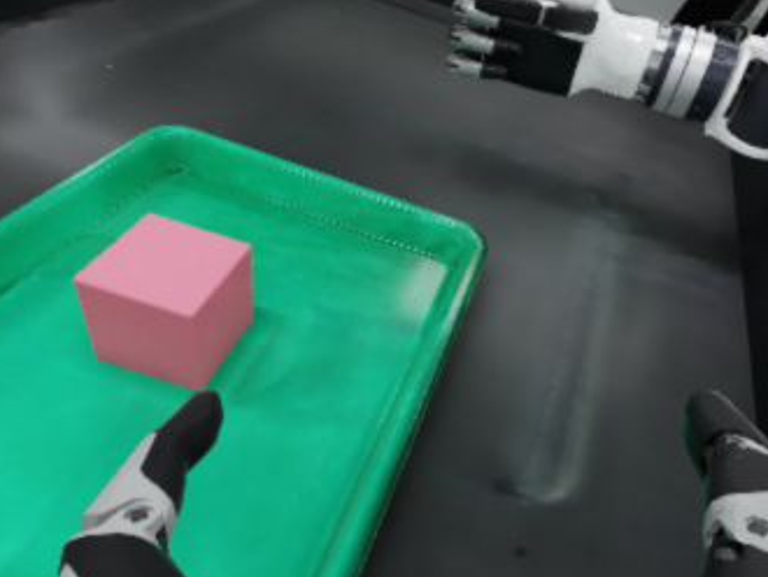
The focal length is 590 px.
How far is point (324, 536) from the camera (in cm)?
27.1
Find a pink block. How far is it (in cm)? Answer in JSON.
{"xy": [145, 287], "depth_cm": 27.8}
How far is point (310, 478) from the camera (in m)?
0.290
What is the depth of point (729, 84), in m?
0.404
